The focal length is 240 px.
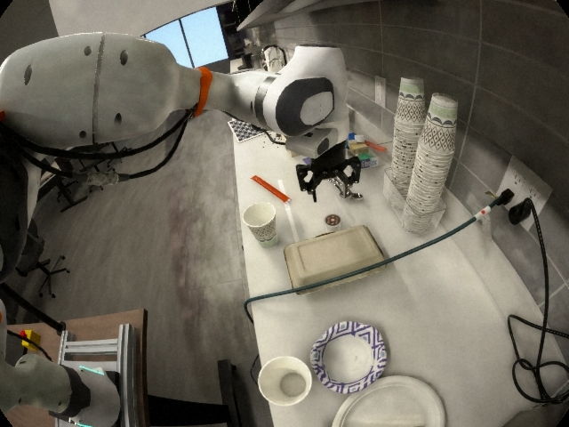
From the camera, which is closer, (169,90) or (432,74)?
(169,90)

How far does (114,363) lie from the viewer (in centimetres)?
41.5

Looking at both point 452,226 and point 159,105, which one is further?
point 452,226

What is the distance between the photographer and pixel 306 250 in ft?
1.818

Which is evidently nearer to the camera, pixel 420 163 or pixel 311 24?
pixel 420 163

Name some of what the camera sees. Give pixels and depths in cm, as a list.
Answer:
- white paper bowl (341, 362): 41.8 cm

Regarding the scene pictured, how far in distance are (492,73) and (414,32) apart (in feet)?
0.904

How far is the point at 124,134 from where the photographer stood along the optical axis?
0.174 metres

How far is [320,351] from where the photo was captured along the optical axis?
0.428 m

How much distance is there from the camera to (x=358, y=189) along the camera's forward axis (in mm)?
782

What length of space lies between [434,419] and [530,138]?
566 millimetres

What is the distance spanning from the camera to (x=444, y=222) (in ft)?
1.980

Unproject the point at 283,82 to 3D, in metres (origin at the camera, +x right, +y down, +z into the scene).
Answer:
(-0.002, -0.173, 0.282)

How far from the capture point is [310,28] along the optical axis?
45.11 inches

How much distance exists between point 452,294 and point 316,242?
37.7cm

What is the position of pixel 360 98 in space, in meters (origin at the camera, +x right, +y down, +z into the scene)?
(0.335, -0.507, 0.929)

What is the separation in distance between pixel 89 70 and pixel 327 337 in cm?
54.3

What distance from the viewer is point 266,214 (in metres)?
0.661
